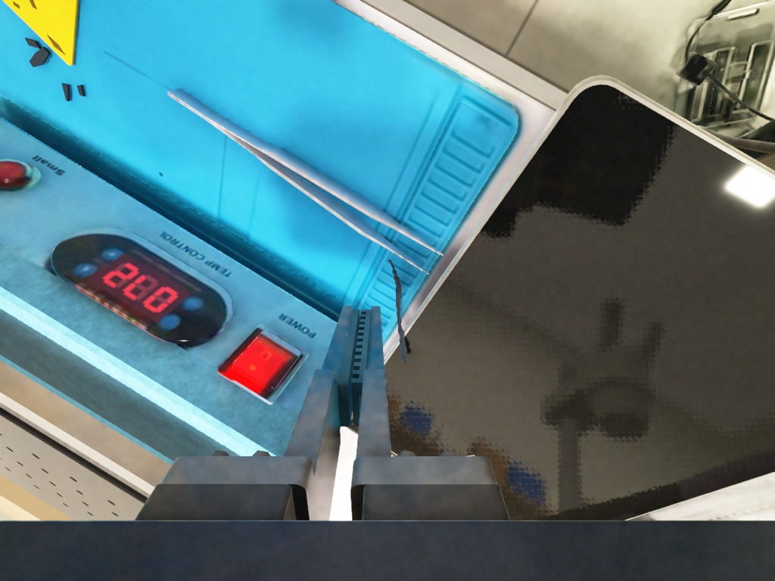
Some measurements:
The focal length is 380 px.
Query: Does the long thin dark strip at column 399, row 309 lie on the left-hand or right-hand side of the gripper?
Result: Right.
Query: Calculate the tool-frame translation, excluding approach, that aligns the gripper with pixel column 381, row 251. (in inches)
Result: Right: 0.3 in, up: 0.8 in.
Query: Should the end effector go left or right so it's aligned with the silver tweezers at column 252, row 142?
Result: Left.
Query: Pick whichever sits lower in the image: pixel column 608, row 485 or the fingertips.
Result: Pixel column 608, row 485.
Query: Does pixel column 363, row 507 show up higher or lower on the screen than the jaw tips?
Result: Lower.
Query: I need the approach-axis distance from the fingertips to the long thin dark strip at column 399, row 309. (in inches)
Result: Approximately 1.3 in.
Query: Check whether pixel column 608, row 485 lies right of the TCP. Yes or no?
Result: Yes.
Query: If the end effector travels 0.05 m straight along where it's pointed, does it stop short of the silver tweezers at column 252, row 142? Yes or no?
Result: No.
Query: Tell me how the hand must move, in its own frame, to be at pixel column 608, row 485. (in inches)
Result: Right: 5.1 in, down: 4.1 in, forward: 0.4 in.
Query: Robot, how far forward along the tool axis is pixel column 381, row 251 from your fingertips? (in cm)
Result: Approximately 3.4 cm.
